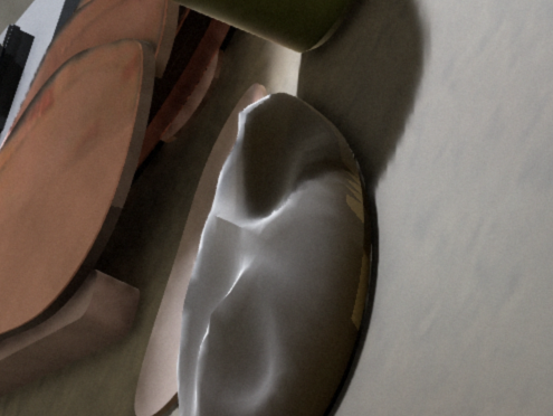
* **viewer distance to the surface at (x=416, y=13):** 0.77 m.
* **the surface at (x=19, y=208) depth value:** 0.99 m.
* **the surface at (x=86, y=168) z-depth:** 0.92 m.
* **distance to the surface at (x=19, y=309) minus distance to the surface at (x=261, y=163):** 0.16 m.
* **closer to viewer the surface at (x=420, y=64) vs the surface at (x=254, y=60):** The surface at (x=420, y=64).
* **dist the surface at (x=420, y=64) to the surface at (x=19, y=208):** 0.28 m.
